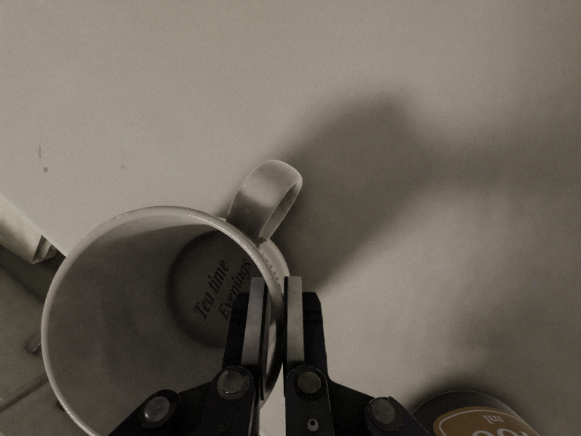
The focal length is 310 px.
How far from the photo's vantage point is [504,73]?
0.673 feet

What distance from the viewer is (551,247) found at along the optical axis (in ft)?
0.672

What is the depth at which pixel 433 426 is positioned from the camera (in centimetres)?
18.6

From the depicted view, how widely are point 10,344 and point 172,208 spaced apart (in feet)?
1.255

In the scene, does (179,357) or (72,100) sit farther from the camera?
(72,100)

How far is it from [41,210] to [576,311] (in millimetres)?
366

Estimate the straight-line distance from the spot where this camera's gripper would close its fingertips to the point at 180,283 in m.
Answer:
0.103

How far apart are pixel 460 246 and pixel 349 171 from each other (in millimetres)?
88

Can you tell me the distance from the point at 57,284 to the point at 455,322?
22.0cm

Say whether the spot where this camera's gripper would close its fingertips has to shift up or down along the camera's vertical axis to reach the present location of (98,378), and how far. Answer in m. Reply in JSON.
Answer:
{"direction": "down", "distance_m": 0.034}

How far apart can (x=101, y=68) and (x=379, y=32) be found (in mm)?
191

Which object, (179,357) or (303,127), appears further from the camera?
(303,127)

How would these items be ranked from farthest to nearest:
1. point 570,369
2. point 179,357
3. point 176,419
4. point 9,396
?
point 9,396
point 570,369
point 179,357
point 176,419

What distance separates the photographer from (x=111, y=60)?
8.55 inches

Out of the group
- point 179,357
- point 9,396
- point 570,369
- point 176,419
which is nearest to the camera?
point 176,419

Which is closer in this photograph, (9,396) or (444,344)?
(444,344)

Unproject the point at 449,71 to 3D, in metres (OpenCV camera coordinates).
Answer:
(0.104, -0.096, 0.207)

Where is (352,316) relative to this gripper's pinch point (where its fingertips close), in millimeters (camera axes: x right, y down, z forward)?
(46, 36, 84)

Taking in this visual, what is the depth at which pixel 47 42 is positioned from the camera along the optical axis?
0.719 ft

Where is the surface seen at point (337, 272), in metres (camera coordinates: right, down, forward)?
(0.031, 0.036, 0.212)

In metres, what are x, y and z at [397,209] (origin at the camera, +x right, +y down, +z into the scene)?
(0.071, -0.006, 0.209)

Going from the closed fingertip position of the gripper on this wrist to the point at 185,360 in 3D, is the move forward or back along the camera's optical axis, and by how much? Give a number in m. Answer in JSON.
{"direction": "forward", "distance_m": 0.047}

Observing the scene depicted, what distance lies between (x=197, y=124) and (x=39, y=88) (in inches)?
4.53

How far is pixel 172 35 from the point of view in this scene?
215mm

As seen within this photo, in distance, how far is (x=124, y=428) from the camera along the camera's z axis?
0.076 meters

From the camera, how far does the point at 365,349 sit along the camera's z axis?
21.1cm

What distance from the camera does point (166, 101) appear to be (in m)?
0.216
